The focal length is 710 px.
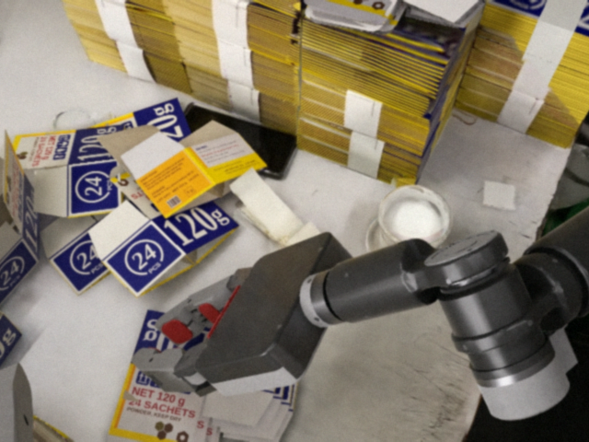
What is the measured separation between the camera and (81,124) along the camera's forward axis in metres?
1.040

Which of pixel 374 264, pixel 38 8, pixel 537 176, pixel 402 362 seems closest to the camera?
pixel 374 264

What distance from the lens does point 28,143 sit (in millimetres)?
995

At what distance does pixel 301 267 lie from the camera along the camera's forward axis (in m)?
0.630

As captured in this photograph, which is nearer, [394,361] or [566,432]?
[394,361]

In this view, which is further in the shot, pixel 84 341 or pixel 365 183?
pixel 365 183

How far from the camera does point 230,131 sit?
39.99 inches

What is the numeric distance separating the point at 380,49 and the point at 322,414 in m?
0.428

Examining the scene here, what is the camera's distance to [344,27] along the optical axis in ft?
2.532

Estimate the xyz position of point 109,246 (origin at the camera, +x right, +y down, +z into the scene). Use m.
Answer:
(-0.230, 0.031, 0.887)

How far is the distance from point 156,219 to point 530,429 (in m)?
1.065

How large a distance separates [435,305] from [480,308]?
0.440 metres

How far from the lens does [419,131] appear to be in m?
0.873

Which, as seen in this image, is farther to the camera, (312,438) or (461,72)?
(461,72)

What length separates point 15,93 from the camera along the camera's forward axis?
3.501 ft

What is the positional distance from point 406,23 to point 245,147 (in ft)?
0.994

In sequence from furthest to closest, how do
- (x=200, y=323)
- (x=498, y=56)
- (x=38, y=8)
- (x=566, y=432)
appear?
(x=566, y=432) → (x=38, y=8) → (x=498, y=56) → (x=200, y=323)

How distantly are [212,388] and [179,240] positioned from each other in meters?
0.275

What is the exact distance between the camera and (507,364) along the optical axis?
477 millimetres

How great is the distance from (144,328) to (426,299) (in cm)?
44.9

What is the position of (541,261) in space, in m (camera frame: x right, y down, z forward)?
(0.180, 0.029, 0.510)

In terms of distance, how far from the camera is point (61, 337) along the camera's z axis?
881mm

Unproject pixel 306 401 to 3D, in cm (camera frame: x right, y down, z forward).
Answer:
(1.5, 21.5, 84.4)
